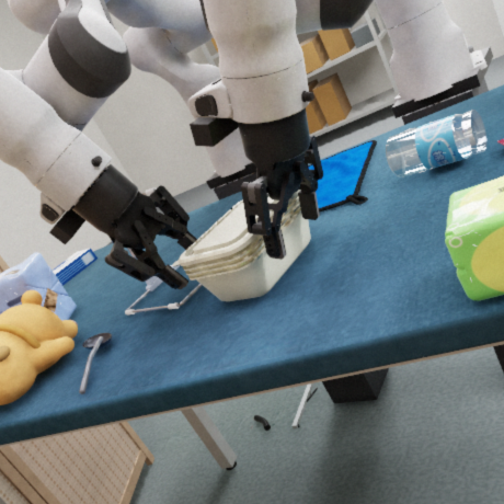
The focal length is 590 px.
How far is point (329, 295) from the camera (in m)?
0.654
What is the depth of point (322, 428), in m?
1.667
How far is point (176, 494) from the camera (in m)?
1.729
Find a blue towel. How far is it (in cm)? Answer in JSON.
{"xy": [340, 190], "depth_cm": 93.7}
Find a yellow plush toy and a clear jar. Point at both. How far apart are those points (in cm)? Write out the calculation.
Yellow plush toy: at (8, 347), depth: about 81.2 cm
Clear jar: at (400, 155), depth: about 82.2 cm
Gap in the image plane: about 60.1 cm
Depth gap = 82.2 - 81.2 = 1.0 cm
Straight-line distance = sqrt(gap in the image plane^2 + depth gap^2) = sqrt(60.1^2 + 1.0^2) = 60.1 cm
